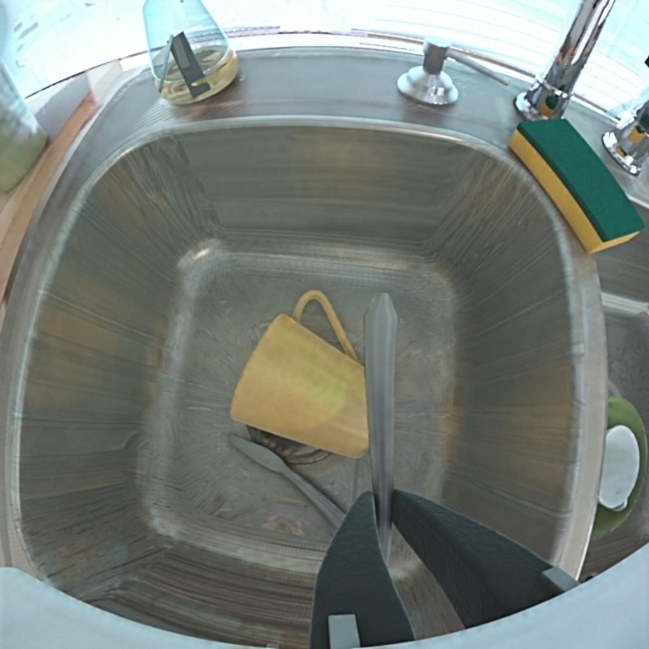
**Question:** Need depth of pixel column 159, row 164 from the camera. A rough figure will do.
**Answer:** Roughly 24 cm from the viewpoint.

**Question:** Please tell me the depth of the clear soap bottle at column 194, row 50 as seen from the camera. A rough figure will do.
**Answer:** Around 16 cm.

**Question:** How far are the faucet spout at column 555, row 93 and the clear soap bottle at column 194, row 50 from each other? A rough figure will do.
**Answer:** My estimate is 28 cm.

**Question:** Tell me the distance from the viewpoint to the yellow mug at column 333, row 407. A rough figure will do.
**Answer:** 24 cm, roughly.

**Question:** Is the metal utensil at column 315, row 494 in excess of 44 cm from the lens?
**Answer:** no

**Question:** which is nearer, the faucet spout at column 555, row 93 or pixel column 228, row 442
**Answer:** That would be the faucet spout at column 555, row 93.

